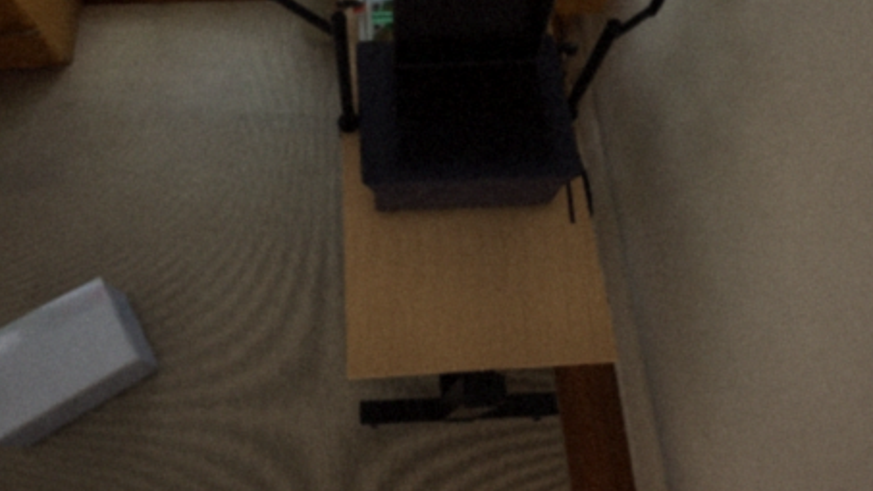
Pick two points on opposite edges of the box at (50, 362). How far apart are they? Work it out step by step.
Actual size: about 37.4 cm
Edges: (24, 315), (80, 415)
Size in the image = sqrt((80 - 24)^2 + (415 - 315)^2) = 115 px
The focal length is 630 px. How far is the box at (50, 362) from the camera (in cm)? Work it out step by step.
Distance from the camera = focal length * actual size / size in the image = 630 * 37.4 / 115 = 204.9 cm
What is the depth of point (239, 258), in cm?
226.5
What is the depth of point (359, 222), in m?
1.554
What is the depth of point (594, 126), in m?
2.296
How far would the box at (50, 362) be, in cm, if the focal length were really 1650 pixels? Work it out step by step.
Distance from the camera = focal length * actual size / size in the image = 1650 * 37.4 / 115 = 536.6 cm
